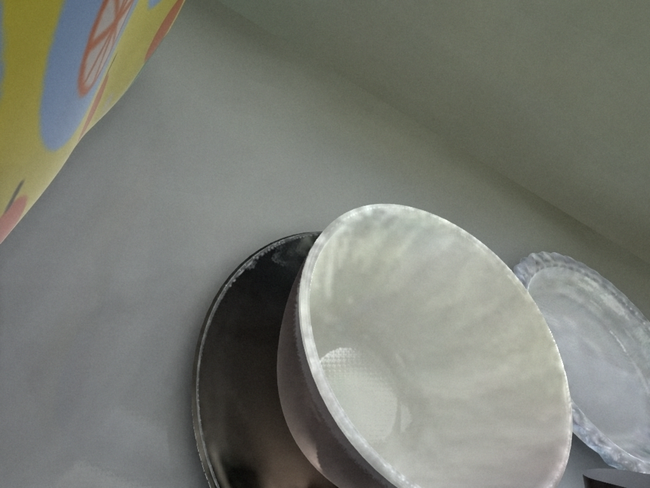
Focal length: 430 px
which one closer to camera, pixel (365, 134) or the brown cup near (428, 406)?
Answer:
The brown cup near (428, 406)
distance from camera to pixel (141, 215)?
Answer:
About 8.1 inches
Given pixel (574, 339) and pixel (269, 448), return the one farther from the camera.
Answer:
Pixel (574, 339)
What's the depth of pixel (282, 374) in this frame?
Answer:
About 5.4 inches
